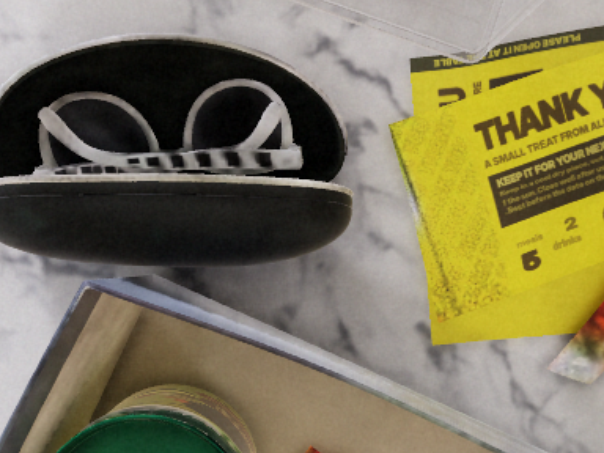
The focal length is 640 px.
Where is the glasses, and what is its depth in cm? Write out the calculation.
Position in the image: (247, 134)
Endpoints: (39, 126), (290, 126)
Size in the image = 290 - 39 = 251 px
True size ≈ 11.1 cm
Depth = focal length * true size / size in the image = 640 * 11.1 / 251 = 28.3 cm
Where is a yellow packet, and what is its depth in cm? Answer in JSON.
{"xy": [576, 290], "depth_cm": 32.4}
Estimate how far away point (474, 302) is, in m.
0.321
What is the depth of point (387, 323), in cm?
32.2
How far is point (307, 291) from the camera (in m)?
0.320
